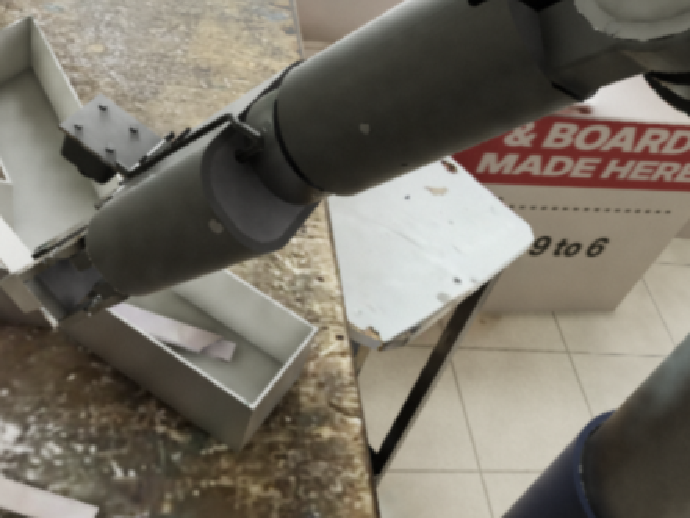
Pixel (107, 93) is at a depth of 67.1 cm.
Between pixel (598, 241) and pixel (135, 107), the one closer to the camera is pixel (135, 107).
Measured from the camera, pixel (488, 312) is 196.9 cm away.
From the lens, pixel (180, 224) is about 27.6 cm away.
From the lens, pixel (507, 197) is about 165.3 cm away.
